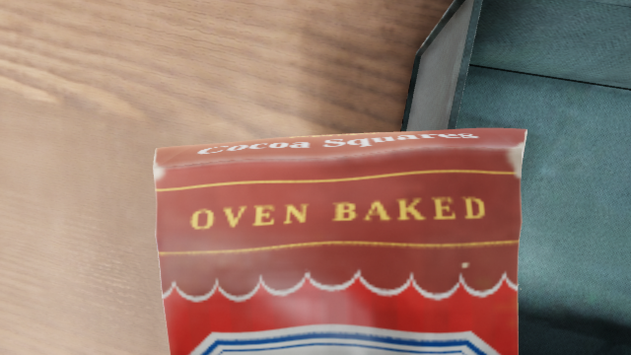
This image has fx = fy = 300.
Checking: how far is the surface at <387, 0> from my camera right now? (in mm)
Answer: Estimated at 183mm.
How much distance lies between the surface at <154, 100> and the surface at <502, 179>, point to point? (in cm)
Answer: 20.9cm or so.
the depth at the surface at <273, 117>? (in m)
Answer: Depth: 0.193m.
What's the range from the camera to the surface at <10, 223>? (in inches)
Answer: Its depth is about 8.3in.
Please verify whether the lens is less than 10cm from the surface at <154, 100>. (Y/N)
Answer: N
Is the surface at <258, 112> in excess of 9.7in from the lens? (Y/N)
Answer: N
